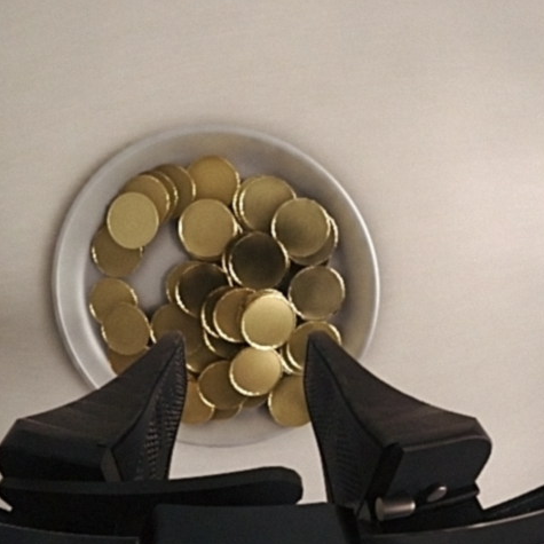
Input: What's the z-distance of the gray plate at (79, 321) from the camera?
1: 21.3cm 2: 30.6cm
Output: 1
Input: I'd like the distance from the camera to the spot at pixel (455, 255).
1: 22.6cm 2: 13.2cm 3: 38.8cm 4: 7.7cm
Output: 1
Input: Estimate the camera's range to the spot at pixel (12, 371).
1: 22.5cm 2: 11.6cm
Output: 1
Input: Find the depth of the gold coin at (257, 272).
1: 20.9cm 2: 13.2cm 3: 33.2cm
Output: 1
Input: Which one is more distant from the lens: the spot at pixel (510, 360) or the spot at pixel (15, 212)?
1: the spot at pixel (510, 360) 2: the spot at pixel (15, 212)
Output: 1
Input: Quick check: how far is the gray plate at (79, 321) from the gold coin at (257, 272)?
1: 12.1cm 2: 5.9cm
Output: 1
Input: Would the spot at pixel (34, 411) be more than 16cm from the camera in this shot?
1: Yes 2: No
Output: 1
